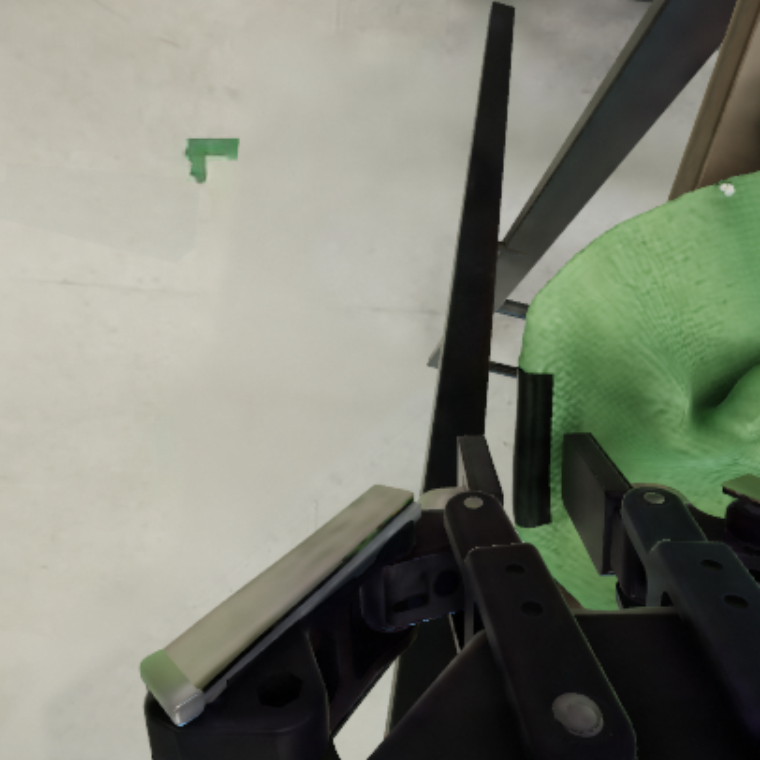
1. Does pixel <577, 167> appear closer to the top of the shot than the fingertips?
yes
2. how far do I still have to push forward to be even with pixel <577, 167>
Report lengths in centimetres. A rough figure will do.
20
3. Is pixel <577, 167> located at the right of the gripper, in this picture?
yes
